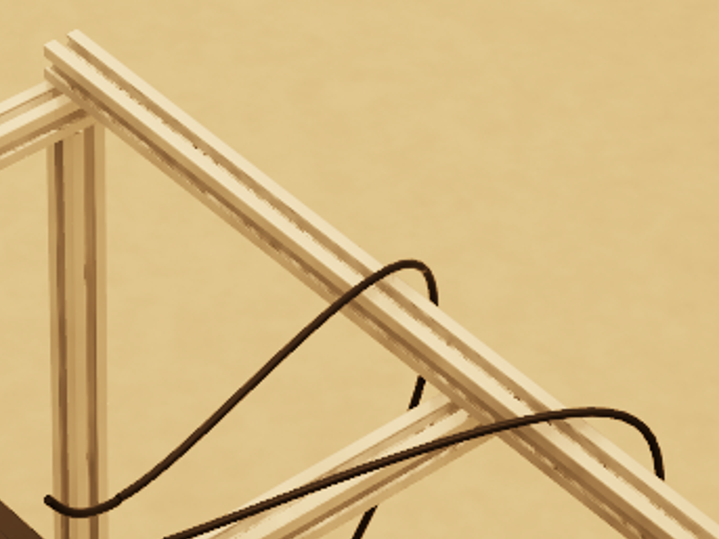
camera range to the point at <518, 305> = 2.9 m.
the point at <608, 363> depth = 2.8 m.
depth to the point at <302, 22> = 3.1 m.
